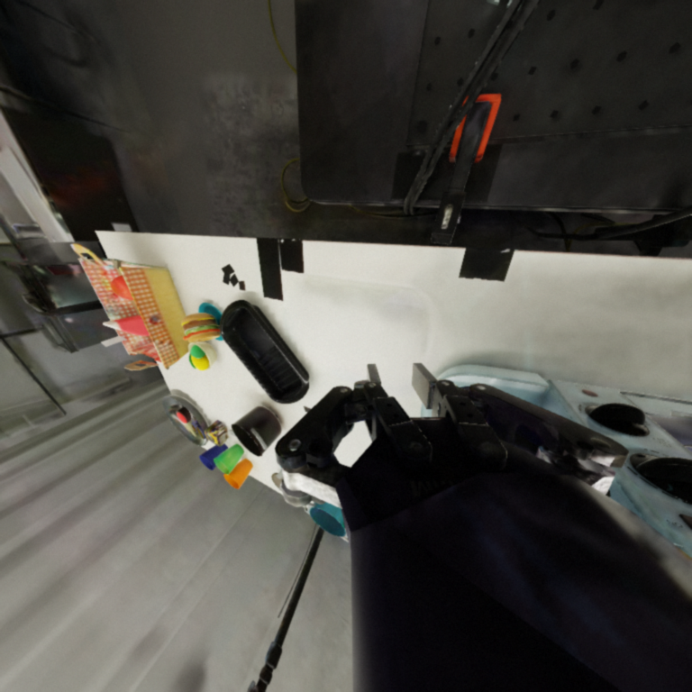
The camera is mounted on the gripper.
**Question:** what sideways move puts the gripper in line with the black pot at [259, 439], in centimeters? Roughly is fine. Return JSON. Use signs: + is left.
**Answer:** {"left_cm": 25}

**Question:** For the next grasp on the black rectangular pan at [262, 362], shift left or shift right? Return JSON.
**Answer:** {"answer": "left"}

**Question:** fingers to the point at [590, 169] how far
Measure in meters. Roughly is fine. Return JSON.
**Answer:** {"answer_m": 0.24}

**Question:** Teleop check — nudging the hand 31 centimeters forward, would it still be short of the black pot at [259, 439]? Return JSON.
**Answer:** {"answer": false}

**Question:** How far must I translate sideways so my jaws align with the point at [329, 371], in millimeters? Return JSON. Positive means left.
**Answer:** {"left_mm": 80}

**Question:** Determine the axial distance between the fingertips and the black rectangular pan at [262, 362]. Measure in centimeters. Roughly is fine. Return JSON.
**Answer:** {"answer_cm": 30}

